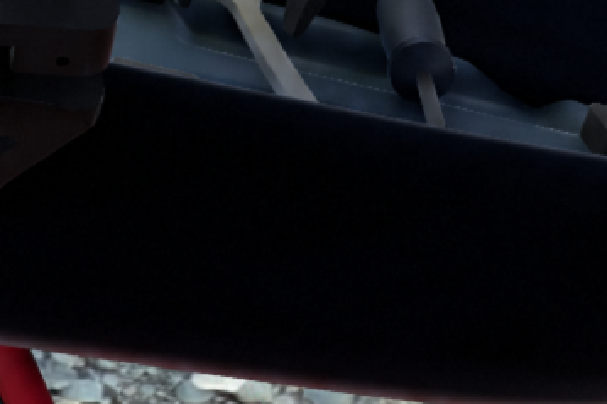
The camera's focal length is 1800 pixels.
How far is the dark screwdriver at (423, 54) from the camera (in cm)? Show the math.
True span: about 2.0 cm
Edges: (387, 61), (449, 50)
Span in pixels = sqrt((449 - 387)^2 + (61 - 50)^2) = 63 px
Distance from the camera = focal length * true span / span in pixels = 1800 * 2.0 / 63 = 57.1 cm
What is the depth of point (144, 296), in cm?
44.3
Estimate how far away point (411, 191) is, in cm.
44.7
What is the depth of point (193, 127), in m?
0.426
